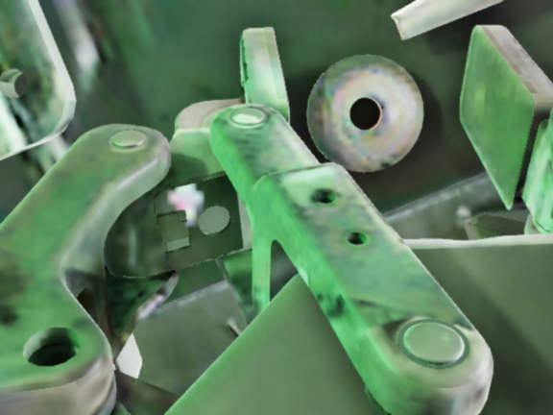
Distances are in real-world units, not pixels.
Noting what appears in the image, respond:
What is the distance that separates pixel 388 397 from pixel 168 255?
0.057 m

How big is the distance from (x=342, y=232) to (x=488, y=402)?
2.5 cm

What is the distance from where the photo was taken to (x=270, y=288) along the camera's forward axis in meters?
0.113

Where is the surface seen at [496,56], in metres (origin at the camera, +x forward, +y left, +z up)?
(0.160, -0.041, 0.028)

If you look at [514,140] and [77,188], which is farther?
[514,140]

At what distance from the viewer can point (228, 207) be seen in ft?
0.428

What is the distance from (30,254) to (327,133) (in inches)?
3.55

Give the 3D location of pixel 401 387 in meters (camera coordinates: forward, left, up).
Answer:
(0.080, -0.012, -0.017)

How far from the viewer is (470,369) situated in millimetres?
80

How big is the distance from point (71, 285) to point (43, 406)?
0.87 inches

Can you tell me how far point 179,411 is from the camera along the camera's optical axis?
0.086 metres

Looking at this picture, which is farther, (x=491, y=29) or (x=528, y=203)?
(x=491, y=29)

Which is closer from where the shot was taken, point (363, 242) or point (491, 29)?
point (363, 242)

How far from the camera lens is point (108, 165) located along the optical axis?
0.118 meters

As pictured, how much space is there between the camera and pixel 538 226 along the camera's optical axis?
14.6cm

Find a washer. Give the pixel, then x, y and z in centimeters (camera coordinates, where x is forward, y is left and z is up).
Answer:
[398,109], at (17.9, -2.6, 2.1)

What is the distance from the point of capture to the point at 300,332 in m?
0.094

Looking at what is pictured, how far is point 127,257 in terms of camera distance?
0.129 meters
